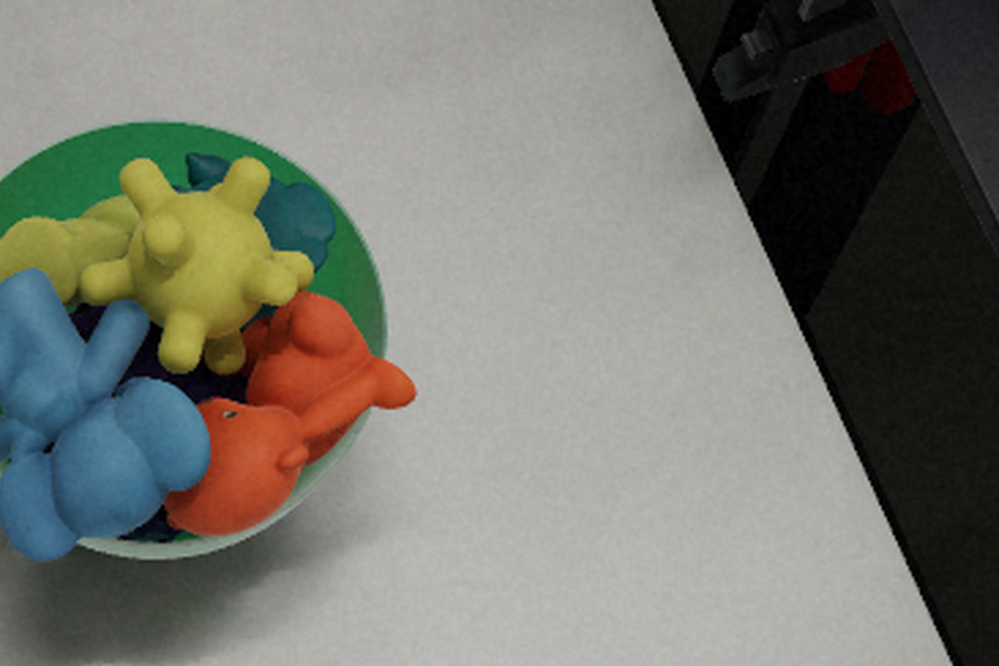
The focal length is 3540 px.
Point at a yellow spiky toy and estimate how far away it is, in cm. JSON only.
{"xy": [192, 263], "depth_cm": 112.4}
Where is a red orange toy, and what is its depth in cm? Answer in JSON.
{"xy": [263, 451], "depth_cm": 112.5}
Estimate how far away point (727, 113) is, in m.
1.63
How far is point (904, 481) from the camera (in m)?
1.92
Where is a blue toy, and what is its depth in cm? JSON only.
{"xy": [28, 345], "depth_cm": 113.4}
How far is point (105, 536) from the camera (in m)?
1.13
